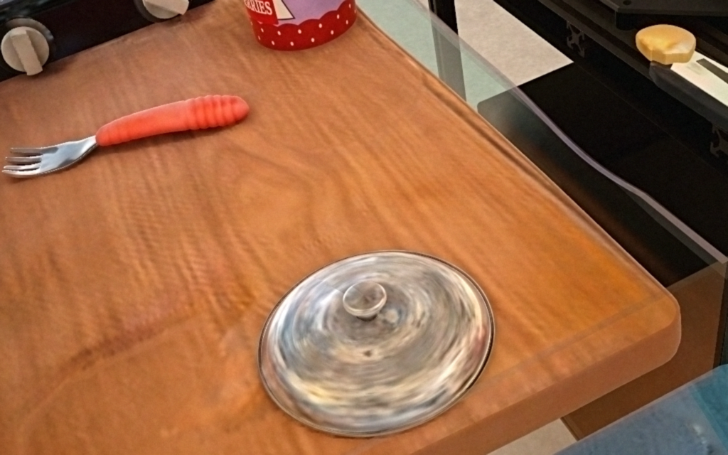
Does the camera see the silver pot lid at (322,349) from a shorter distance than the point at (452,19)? yes
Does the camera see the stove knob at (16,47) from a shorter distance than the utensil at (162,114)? no
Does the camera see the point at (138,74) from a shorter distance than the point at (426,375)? no
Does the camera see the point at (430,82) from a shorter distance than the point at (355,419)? no
